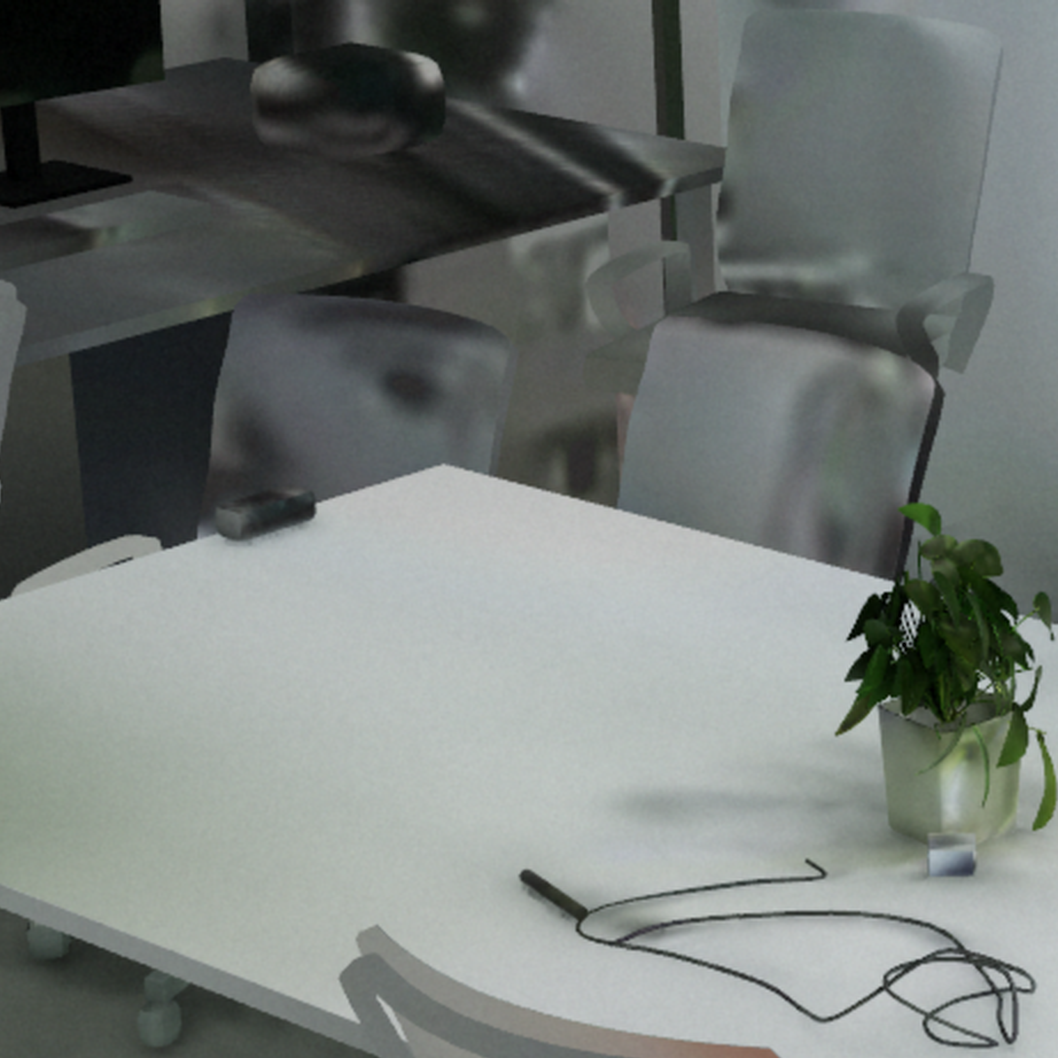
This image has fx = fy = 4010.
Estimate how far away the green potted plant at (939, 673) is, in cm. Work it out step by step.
Actual span: about 18.7 cm
Edge pixels: (847, 675), (1041, 672)
Apparent span = sqrt((1041 - 847)^2 + (675 - 672)^2) = 194 px
Distance from the camera = focal length * actual span / apparent span = 4010 * 18.7 / 194 = 386.5 cm
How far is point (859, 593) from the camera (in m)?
4.520
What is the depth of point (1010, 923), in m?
3.643
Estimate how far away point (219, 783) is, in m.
3.979
